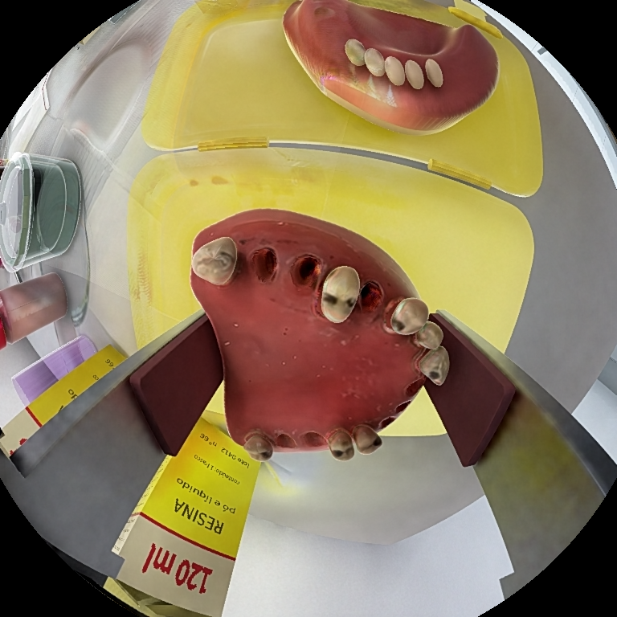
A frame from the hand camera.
Can you estimate how far the pink jar seen at (37,303) is from the spot at pixel (114,274) (cm)? Answer in JSON. -> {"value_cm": 7.2}
which one is more distant the greenish transparent jar seen at (65,183) or the spot at pixel (385,485)
Answer in JSON. -> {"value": "spot at pixel (385,485)"}
Would you say the spot at pixel (120,410) or the spot at pixel (578,280) is farther from the camera? Answer in JSON. -> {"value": "spot at pixel (578,280)"}
From the camera, how far is the pink jar seen at (37,303) (cm)? Answer in JSON. -> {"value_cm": 8.6}
Is the spot at pixel (234,402) farther from the camera than the spot at pixel (114,274), or is it the other way around? Answer in JSON. -> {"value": "spot at pixel (114,274)"}
Calculate the distance from the spot at pixel (578,280) to the greenish transparent jar seen at (65,183). In cm, please. Answer in JSON. -> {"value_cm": 32.1}
Which one is closer up, the spot at pixel (308,345) or the spot at pixel (107,295)? Answer in JSON. -> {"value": "spot at pixel (308,345)"}
